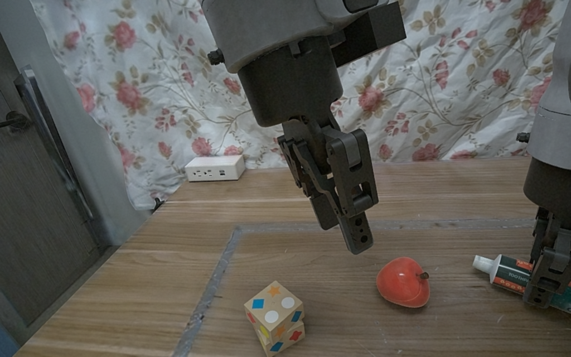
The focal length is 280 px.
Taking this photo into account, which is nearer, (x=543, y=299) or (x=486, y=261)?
(x=543, y=299)

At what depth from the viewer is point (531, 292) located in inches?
12.14

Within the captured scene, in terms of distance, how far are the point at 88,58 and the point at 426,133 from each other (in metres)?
0.803

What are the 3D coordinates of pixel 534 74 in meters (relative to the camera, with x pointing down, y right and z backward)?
(-0.225, 0.538, -0.605)

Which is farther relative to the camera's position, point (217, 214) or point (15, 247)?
point (15, 247)

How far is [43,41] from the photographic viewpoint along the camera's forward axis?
1458 millimetres

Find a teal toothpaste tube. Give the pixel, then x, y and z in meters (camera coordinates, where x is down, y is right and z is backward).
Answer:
[512,273], at (0.112, 0.270, -0.332)

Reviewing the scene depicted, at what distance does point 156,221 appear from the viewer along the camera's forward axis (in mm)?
595

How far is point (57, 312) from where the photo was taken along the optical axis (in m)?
0.403

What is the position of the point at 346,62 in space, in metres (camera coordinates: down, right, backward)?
(-0.099, 0.051, -0.237)

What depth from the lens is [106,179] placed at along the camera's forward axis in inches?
70.08

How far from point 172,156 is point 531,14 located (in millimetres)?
867

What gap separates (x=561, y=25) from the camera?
23.4 centimetres

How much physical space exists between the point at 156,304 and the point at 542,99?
508mm

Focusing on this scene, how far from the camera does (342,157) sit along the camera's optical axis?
6.97 inches

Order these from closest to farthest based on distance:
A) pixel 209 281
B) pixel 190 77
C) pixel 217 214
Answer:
1. pixel 209 281
2. pixel 217 214
3. pixel 190 77

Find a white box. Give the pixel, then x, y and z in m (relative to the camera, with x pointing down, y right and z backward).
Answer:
(231, 170), at (-0.019, -0.139, -0.716)

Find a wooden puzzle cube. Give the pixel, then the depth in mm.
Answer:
(272, 317), 302 mm

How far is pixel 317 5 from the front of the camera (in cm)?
18.3

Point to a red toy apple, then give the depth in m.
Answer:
[415,289], 0.319 m

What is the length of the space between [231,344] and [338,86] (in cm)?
30.9
